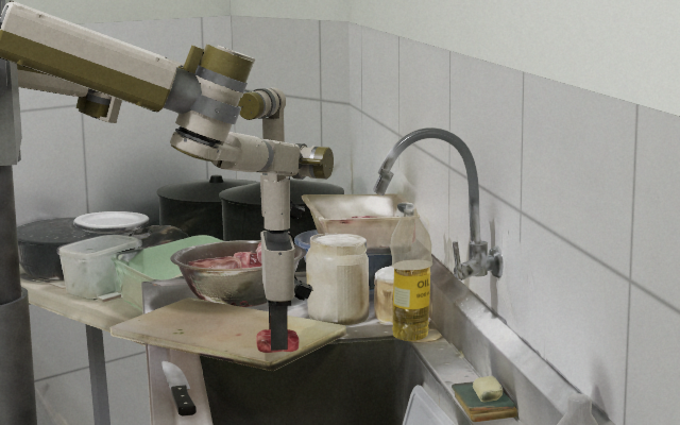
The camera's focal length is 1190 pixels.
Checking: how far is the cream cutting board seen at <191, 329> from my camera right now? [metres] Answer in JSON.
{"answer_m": 2.13}
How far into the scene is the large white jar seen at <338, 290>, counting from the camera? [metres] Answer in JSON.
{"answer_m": 2.18}
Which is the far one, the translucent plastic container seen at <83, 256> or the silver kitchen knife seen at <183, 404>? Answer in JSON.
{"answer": "translucent plastic container"}
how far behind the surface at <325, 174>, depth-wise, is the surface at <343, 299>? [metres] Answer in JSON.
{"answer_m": 0.31}
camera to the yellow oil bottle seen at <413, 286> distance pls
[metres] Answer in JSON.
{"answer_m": 2.07}
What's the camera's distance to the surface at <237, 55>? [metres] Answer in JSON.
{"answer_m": 1.52}
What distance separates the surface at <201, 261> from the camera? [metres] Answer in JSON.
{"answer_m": 2.32}
